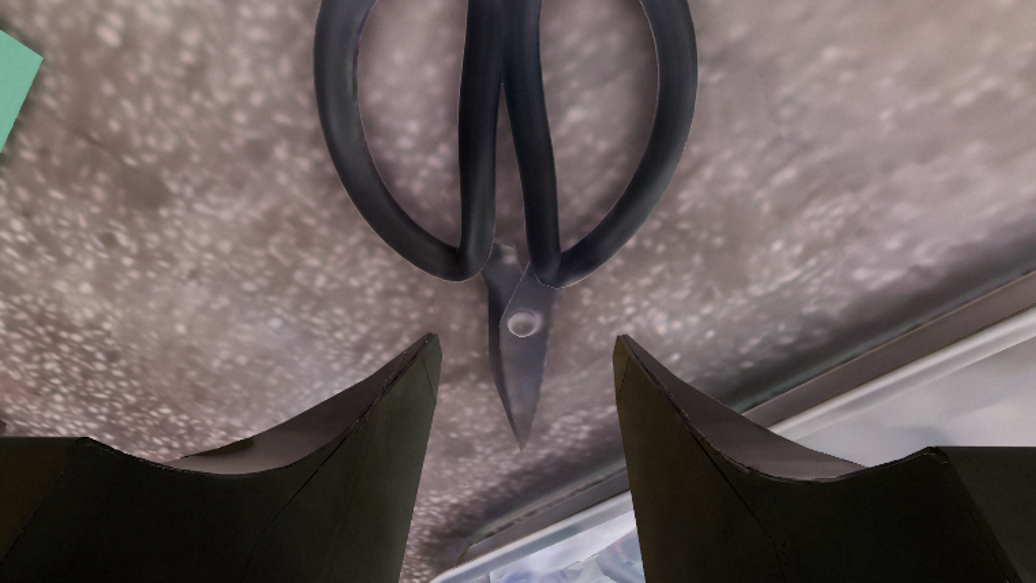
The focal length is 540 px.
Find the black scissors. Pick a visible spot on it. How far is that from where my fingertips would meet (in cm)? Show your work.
Where the fingertips would meet: pixel (526, 330), depth: about 14.4 cm
Black scissors: pixel (519, 7), depth: about 10.5 cm
Ahead = object depth - fingertip depth = 10.5 - 14.4 = -3.9 cm
Right of the fingertips: about 0.0 cm
Down from the fingertips: about -7.1 cm
Straight-line distance = sqrt(ahead^2 + right^2 + down^2) = sqrt((-3.9)^2 + 0.0^2 + (-7.1)^2) = 8.1 cm
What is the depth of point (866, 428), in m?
0.184
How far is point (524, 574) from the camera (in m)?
0.218
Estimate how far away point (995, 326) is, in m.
0.128
